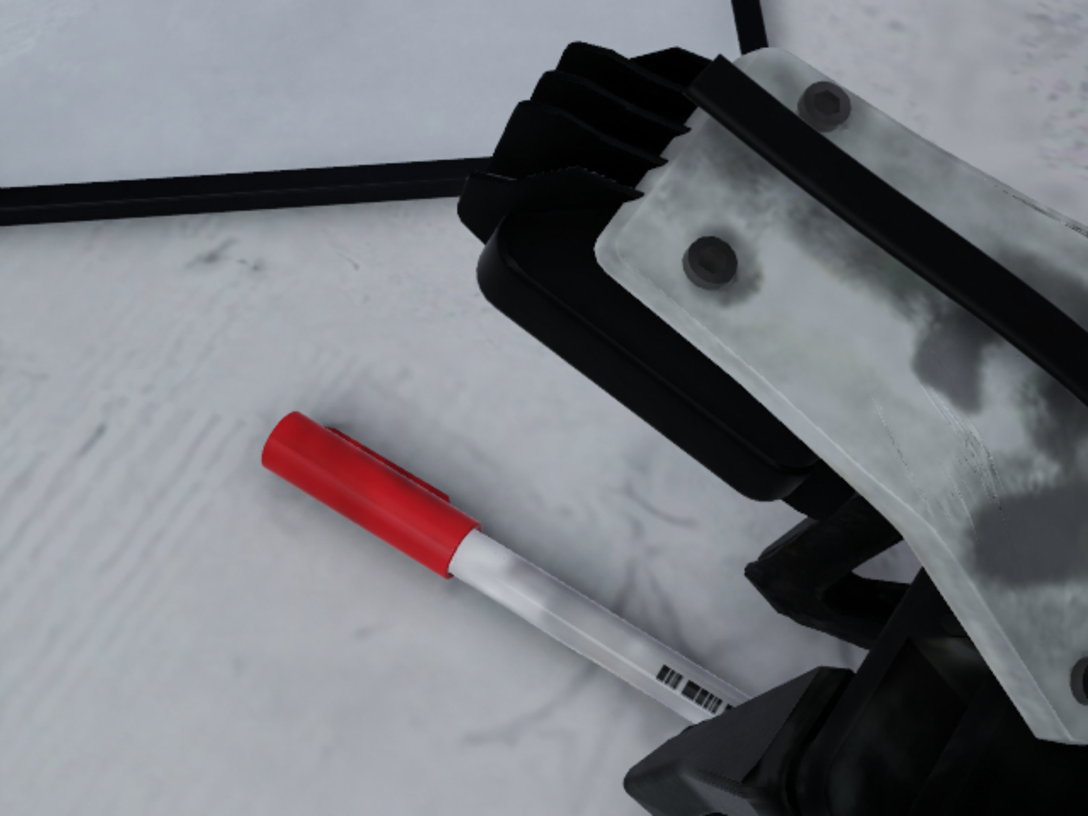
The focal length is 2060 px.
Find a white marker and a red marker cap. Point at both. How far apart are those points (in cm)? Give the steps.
White marker: pixel (490, 577), depth: about 37.1 cm
Red marker cap: pixel (317, 461), depth: about 37.9 cm
Difference in the image plane: about 3.8 cm
Depth difference = 37.9 - 37.1 = 0.8 cm
Total distance = sqrt(difference in the image plane^2 + depth difference^2) = sqrt(3.8^2 + 0.8^2) = 3.9 cm
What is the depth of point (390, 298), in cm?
41.2
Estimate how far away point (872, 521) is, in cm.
31.1
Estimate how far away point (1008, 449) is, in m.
0.230
